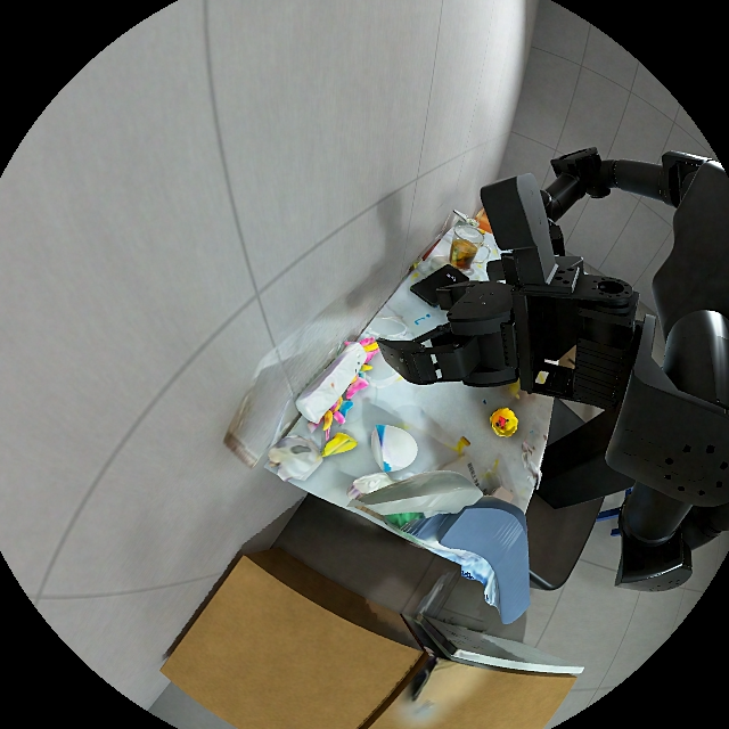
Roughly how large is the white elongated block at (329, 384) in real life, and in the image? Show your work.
True span ≈ 15.6 cm
Opposite edges: (303, 415), (362, 347)
Span in the image = √((362 - 303)² + (415 - 347)²) = 90 px
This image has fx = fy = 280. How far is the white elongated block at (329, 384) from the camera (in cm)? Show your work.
Depth = focal length · true span / span in the image = 280 · 15.6 / 90 = 48.5 cm
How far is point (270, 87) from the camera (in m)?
0.12
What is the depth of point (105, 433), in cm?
14.3
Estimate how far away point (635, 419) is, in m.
0.10
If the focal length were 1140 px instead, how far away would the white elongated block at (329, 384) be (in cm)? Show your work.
Depth = focal length · true span / span in the image = 1140 · 15.6 / 90 = 197.6 cm
